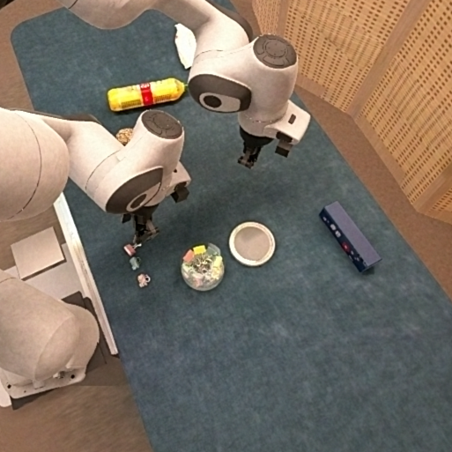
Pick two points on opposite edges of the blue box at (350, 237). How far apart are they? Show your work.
Physical span ≈ 16.3 cm
Edges: (327, 205), (371, 266)
Span in the image = √((371 - 327)² + (266 - 205)²) = 75 px
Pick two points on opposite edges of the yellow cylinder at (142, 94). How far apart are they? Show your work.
Physical span ≈ 21.2 cm
Edges: (109, 101), (184, 86)
Span in the image = √((184 - 109)² + (101 - 86)²) = 76 px
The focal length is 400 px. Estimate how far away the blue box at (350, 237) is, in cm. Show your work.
Depth = focal length · physical span / span in the image = 400 · 16.3 / 75 = 86.9 cm
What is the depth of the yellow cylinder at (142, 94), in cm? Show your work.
Depth = focal length · physical span / span in the image = 400 · 21.2 / 76 = 111.6 cm
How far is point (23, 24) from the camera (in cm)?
132.8
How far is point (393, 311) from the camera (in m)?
0.877
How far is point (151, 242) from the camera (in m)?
0.975
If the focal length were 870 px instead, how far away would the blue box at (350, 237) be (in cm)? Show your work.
Depth = focal length · physical span / span in the image = 870 · 16.3 / 75 = 189.1 cm
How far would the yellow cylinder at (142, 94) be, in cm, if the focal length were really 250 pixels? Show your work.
Depth = focal length · physical span / span in the image = 250 · 21.2 / 76 = 69.7 cm
